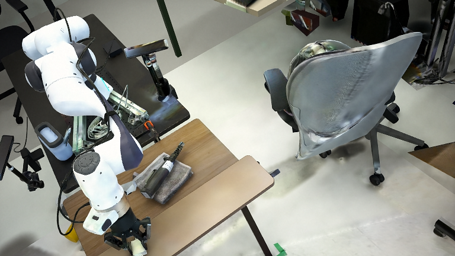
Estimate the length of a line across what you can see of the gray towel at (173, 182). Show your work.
Real size: about 17.2 cm
Endpoints: (161, 203), (185, 164)
Size in the image = sqrt((185 - 161)^2 + (203 - 164)^2) = 46 px
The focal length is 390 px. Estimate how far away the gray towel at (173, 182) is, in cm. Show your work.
Distance from the camera = focal length * real size / size in the image = 390 * 17.2 / 46 = 145.8 cm
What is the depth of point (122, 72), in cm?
199.4
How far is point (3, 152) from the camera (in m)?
1.292
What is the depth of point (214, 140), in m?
1.583
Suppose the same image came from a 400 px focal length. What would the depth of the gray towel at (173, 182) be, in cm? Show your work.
Distance from the camera = focal length * real size / size in the image = 400 * 17.2 / 46 = 149.6 cm
